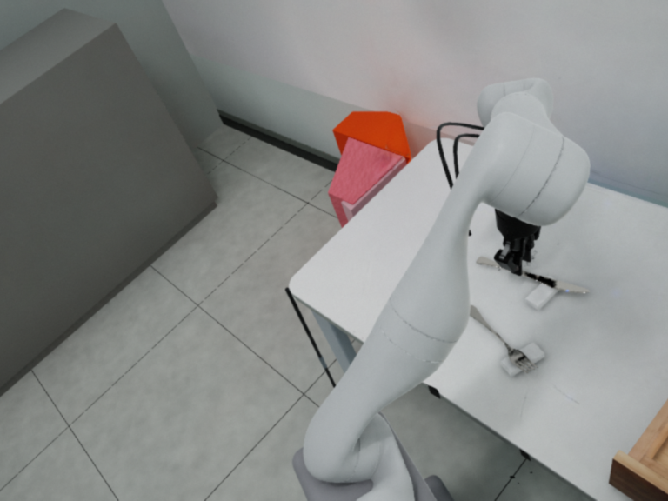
Prompt: the point at (235, 291) or the silver fork near (513, 356) nearer to camera
Response: The silver fork near (513, 356)

Prompt: Is the point at (437, 298) or the silver knife near (569, 288) the nearer one?
Response: The point at (437, 298)

Prompt: Which of these two is further from the camera: the point at (320, 174), the point at (542, 190)?
Response: The point at (320, 174)

Prompt: What's the z-distance of the point at (181, 236) from the camera? No need to be exact. Write numbers in words.
Response: Eight feet

Prompt: What's the camera depth reading for the point at (96, 110)? No need to be exact. Write numbers in words.
Response: Six feet

